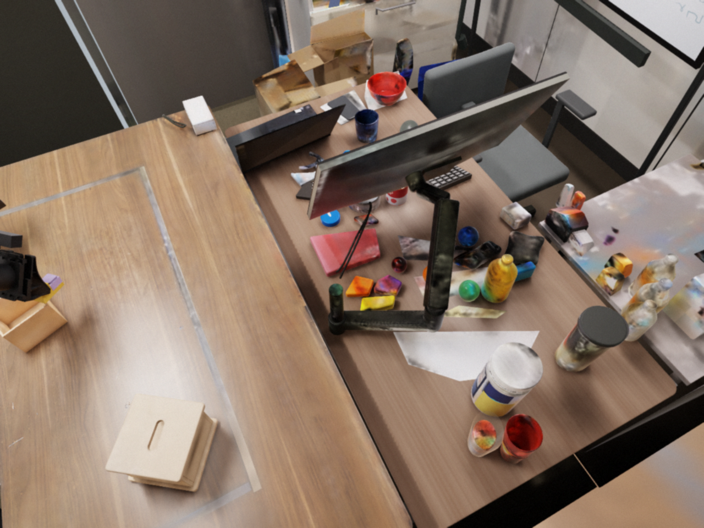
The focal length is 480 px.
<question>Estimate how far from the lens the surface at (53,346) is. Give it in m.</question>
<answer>1.18</answer>
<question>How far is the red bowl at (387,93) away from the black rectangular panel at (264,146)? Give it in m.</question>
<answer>0.60</answer>
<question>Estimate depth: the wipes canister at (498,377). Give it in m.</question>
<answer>1.00</answer>
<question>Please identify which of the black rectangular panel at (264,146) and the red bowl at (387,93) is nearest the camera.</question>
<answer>black rectangular panel</answer>
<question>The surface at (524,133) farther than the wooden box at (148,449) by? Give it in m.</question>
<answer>1.16</answer>
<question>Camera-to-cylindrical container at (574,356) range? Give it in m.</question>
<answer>1.14</answer>
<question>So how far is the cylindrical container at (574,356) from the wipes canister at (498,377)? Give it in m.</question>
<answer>0.26</answer>
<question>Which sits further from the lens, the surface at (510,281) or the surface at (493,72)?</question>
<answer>surface at (493,72)</answer>
